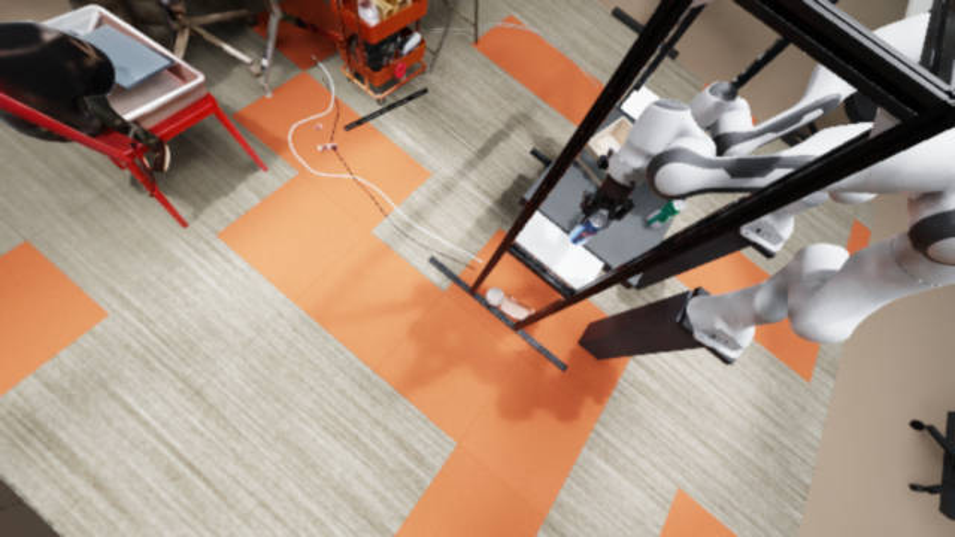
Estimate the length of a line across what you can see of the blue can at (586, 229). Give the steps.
Real size ~ 13.4 cm
Edges: (570, 243), (605, 214)
Apparent size = sqrt((605 - 570)**2 + (243 - 214)**2) = 45 px
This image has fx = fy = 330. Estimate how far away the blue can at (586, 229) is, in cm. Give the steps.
Distance = focal length * real size / apparent size = 330 * 13.4 / 45 = 98.3 cm
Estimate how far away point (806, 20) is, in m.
0.340
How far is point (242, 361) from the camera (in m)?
1.425
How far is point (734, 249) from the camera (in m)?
1.346
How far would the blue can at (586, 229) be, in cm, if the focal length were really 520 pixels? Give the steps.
Distance = focal length * real size / apparent size = 520 * 13.4 / 45 = 154.8 cm
